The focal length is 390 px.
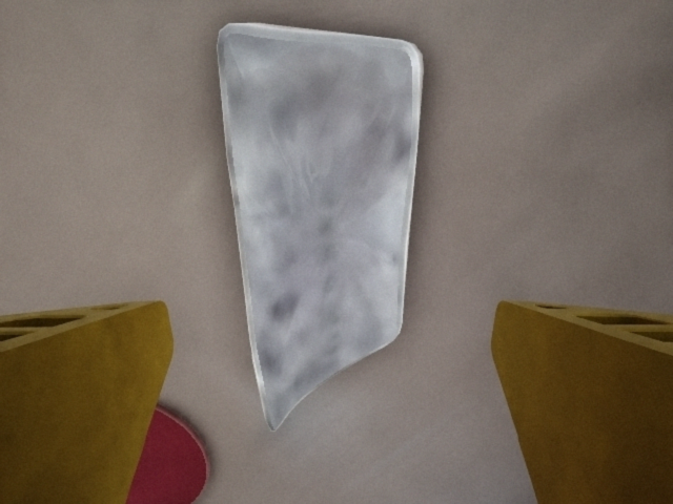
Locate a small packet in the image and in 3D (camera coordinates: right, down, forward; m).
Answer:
(292, 203), at (-0.012, -0.014, 0.111)

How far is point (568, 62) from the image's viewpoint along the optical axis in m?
0.120

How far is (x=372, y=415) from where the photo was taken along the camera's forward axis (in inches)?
7.04

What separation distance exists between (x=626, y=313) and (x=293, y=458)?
0.167 m

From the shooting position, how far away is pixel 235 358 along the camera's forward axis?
0.538ft

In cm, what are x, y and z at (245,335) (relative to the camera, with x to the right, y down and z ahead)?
(-3.7, 3.4, 15.9)

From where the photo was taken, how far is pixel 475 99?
0.407ft

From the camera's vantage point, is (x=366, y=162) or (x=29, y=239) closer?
(x=366, y=162)

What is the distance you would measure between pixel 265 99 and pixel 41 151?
8.6 centimetres

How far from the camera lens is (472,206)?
139 mm

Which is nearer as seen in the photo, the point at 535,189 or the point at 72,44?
the point at 72,44

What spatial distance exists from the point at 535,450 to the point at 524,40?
0.370ft

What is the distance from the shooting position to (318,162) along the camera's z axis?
0.106 metres

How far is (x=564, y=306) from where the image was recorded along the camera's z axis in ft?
0.259

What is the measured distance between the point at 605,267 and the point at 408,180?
95 millimetres

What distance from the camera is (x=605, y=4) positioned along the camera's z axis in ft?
0.375

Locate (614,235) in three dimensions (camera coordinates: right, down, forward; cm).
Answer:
(10.4, -0.6, 14.5)

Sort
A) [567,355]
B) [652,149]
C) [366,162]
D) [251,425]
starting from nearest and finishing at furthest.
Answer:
1. [567,355]
2. [366,162]
3. [652,149]
4. [251,425]
